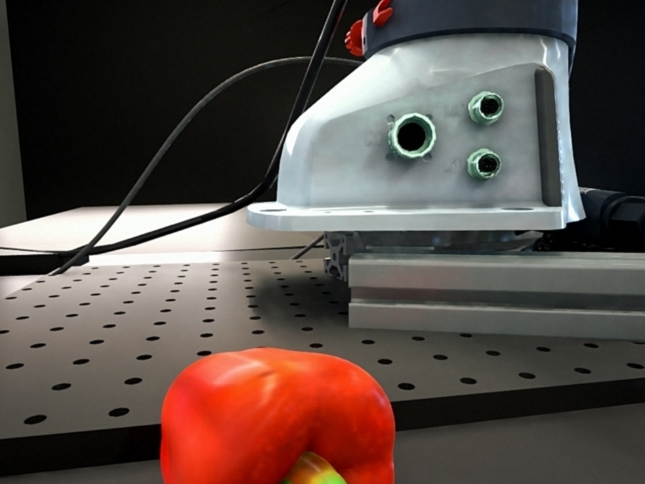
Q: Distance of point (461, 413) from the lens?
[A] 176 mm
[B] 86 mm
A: A
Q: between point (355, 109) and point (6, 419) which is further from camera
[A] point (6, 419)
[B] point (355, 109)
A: B
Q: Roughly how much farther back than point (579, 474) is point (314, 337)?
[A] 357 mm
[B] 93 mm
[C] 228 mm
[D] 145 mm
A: B
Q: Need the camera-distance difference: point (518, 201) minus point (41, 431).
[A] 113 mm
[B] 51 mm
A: A
